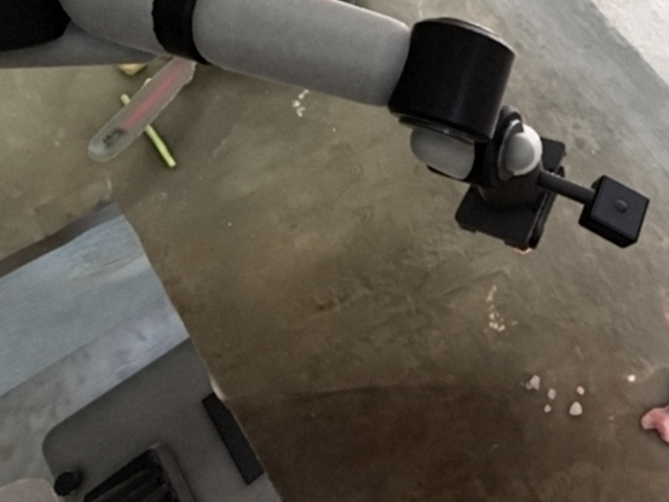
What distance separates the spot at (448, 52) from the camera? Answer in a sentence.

It's 23.6 centimetres away.

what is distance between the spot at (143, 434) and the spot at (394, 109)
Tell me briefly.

Straight line: 118.1 centimetres.

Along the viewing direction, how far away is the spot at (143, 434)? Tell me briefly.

129.8 centimetres, roughly.

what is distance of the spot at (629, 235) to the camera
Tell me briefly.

Close to 33.5 centimetres.

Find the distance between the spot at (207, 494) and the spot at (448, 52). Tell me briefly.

Estimated: 121.0 centimetres.

